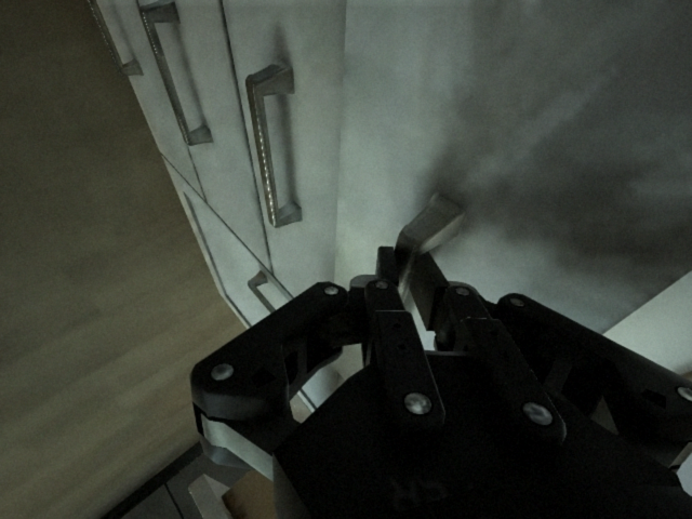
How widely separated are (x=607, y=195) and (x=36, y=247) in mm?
1044

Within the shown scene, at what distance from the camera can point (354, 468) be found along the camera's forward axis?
6.6cm

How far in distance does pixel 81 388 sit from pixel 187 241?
63.0cm

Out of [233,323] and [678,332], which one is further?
[233,323]

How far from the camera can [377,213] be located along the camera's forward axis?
0.21 m

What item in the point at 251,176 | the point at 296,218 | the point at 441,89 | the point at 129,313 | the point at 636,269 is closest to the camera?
the point at 636,269

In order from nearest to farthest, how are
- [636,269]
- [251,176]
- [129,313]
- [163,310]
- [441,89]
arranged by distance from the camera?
[636,269] < [441,89] < [251,176] < [129,313] < [163,310]

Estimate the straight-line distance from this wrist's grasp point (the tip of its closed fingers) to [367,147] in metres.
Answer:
0.07

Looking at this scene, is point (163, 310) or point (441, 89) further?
point (163, 310)

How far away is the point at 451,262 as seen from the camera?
179mm

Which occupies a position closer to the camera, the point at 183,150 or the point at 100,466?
the point at 183,150

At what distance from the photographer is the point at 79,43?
629mm

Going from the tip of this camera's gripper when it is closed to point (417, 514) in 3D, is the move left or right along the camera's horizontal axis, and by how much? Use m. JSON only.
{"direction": "left", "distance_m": 0.018}

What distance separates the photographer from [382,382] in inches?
3.26

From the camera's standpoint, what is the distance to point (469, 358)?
99 millimetres

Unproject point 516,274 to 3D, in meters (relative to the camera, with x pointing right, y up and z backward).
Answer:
(0.074, -0.006, -0.151)

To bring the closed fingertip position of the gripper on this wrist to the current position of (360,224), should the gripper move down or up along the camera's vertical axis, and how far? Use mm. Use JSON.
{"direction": "up", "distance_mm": 26}

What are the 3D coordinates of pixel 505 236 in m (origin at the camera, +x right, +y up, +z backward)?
(0.067, 0.010, -0.146)

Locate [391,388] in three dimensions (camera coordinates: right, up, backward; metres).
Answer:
(0.010, -0.028, -0.076)

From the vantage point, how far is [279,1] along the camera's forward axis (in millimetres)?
215

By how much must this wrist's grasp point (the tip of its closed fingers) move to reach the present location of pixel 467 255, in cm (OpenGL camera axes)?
(3.2, 0.5, 0.4)

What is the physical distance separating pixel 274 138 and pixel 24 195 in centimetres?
72.2

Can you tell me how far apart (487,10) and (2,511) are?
2.02 meters

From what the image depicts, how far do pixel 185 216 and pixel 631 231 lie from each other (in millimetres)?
1073

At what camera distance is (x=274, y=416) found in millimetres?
82

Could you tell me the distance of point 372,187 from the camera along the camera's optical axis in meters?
0.20

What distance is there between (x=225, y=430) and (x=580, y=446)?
0.261ft
